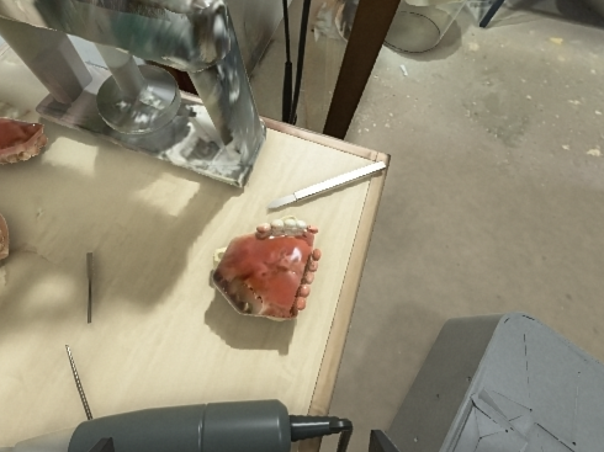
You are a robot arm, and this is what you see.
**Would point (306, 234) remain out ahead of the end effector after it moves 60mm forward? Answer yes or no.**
yes

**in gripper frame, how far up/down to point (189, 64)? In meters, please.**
up: 0.12m

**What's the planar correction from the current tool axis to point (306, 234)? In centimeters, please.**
right: 3cm / up: 3cm

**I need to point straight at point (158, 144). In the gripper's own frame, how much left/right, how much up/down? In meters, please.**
left: 0.07m / up: 0.08m

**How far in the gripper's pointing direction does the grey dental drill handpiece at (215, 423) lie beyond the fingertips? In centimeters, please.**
4cm

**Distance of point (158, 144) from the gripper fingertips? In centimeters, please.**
20cm

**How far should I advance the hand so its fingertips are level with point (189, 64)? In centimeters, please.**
8cm

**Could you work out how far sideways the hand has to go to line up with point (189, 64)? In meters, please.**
left: 0.03m

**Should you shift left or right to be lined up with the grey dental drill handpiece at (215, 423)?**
left

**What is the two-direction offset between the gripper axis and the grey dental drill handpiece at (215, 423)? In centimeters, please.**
left: 2cm / down: 5cm

